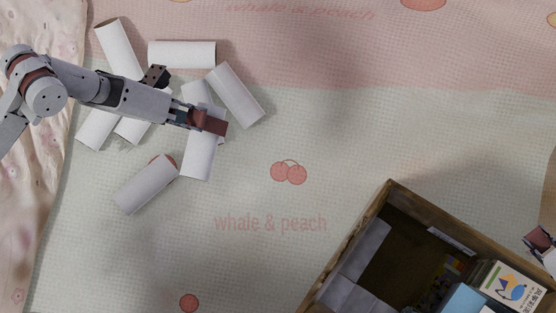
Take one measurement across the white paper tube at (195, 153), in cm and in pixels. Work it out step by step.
True span ≈ 4.0 cm
Edges: (185, 151), (214, 158)
Span in the image = √((214 - 185)² + (158 - 151)²) = 30 px
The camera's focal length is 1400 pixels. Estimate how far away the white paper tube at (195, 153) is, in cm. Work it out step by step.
Distance = focal length · true span / span in the image = 1400 · 4.0 / 30 = 186.7 cm
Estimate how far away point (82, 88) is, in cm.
170.0
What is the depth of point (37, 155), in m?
2.076
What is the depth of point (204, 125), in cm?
184.6
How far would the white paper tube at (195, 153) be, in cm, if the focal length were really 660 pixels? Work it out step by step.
Distance = focal length · true span / span in the image = 660 · 4.0 / 30 = 88.0 cm
